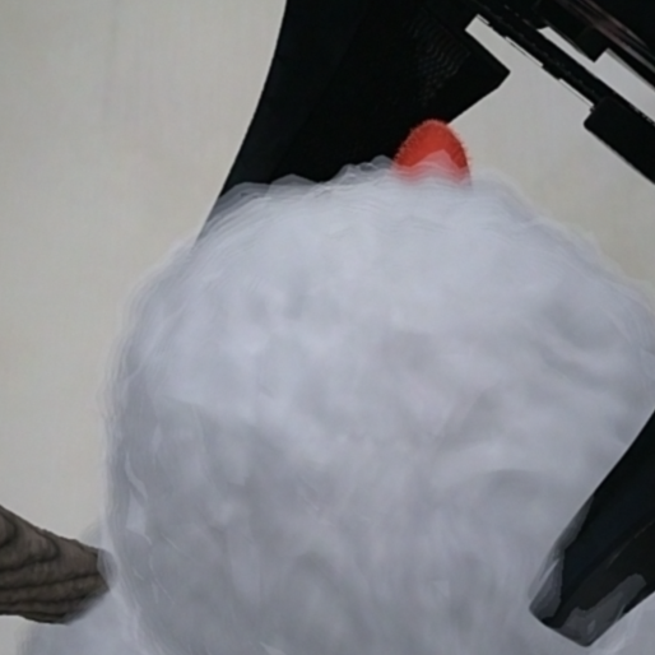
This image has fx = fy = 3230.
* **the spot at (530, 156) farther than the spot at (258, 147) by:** 0.335 m
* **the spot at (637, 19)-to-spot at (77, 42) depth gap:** 0.419 m
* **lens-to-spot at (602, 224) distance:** 0.921 m
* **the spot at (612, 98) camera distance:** 0.586 m
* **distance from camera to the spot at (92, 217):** 0.913 m
